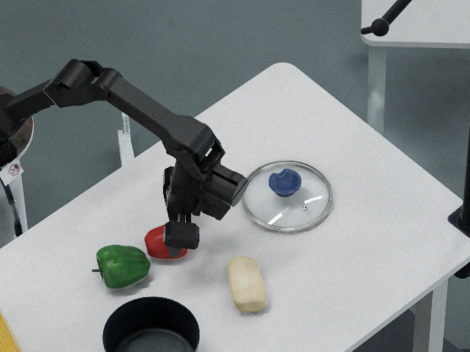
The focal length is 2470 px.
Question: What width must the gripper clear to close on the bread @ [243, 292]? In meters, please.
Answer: 0.06 meters

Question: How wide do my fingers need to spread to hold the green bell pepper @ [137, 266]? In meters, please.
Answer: 0.09 meters

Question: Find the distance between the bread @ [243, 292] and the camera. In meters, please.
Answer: 4.40 meters

